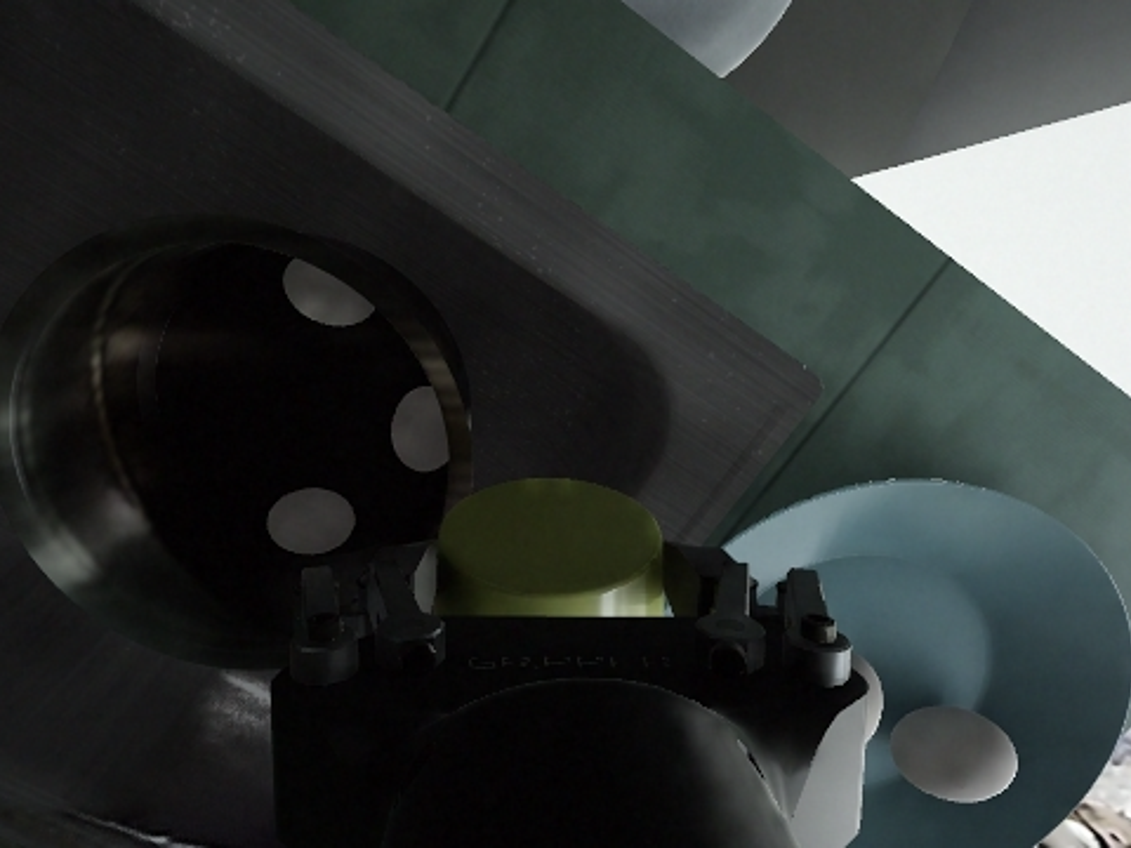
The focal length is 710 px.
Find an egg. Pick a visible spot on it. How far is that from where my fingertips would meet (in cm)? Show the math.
Where the fingertips would meet: at (548, 542), depth ≈ 22.7 cm
Egg: at (319, 519), depth ≈ 43.4 cm
Ahead = object depth - fingertip depth = 43.4 - 22.7 = 20.7 cm
Right of the fingertips ≈ -14.1 cm
Down from the fingertips ≈ 2.1 cm
Straight-line distance = √(ahead² + right² + down²) = √(20.7² + (-14.1)² + 2.1²) = 25.1 cm
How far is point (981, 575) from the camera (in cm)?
33.1
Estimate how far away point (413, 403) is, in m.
0.419
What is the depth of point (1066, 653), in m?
0.332
